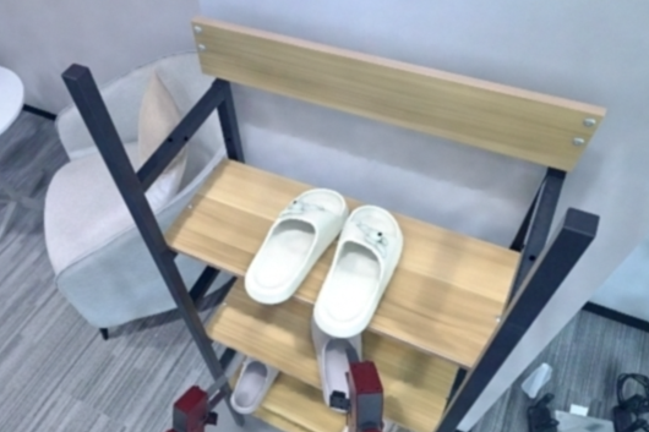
width check, the white slipper at 299,230 vs 4 centimetres: is it wider
(A) No
(B) Yes
-> (B)
How far apart are the grey slipper at 247,392 and the translucent whitish slab at 535,383 in real space, point to point?
(A) 195.9 centimetres
(B) 97.4 centimetres
-> (B)
I'd like the distance from the camera to the translucent whitish slab at 535,383.
(A) 94.4 centimetres
(B) 167.4 centimetres
-> (B)
Which of these is closer to the viewer: the shoe rack at 437,332 or the grey slipper at 247,392?
(A) the grey slipper
(B) the shoe rack
-> (B)
